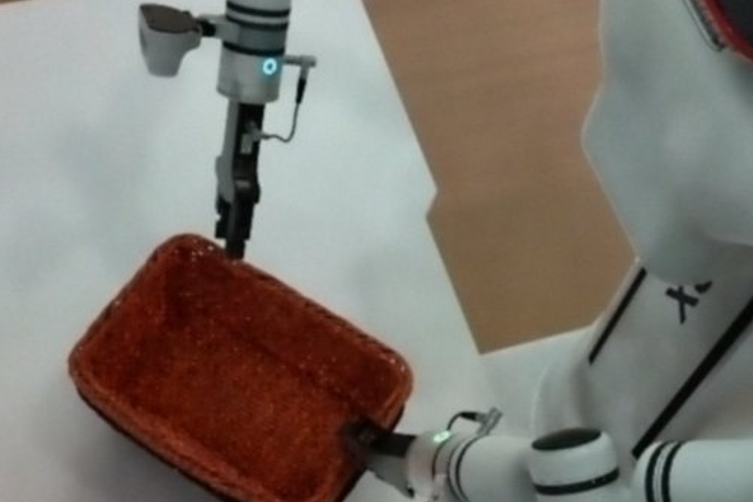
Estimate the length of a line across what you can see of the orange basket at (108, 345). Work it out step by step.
Actual span: about 21.3 cm
Opposite edges: (180, 466), (294, 289)
Span in pixels = sqrt((294 - 180)^2 + (466 - 289)^2) = 211 px
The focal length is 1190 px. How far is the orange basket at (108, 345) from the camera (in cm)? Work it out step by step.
Distance = focal length * actual span / span in pixels = 1190 * 21.3 / 211 = 120.1 cm
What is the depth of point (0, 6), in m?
1.525
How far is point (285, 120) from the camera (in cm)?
146.2
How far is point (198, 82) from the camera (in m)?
1.483
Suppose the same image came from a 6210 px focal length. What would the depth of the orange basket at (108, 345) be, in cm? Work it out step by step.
Distance = focal length * actual span / span in pixels = 6210 * 21.3 / 211 = 626.9 cm
